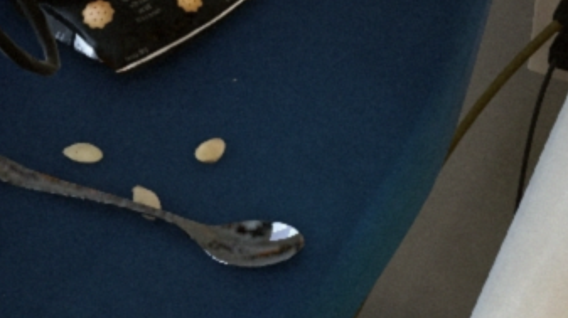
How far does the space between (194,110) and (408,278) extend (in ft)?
2.96

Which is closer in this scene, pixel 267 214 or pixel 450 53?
pixel 267 214

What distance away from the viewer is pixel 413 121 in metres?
1.09

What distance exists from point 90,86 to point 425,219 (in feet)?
2.76

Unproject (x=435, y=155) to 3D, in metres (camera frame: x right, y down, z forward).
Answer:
(0.082, -0.002, 1.087)

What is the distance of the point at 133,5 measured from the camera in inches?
43.39

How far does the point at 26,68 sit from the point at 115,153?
1.276 feet

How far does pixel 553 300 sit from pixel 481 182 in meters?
1.28

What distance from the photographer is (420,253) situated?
75.85 inches

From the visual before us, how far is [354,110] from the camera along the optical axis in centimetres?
109.0

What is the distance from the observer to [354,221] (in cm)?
103.6

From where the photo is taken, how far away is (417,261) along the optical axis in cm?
193.7

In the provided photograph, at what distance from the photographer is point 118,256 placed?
1.01m

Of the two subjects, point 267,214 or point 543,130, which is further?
point 543,130

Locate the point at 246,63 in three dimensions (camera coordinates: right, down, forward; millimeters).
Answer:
(-20, -53, 1110)

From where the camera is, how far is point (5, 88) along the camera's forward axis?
42.83 inches
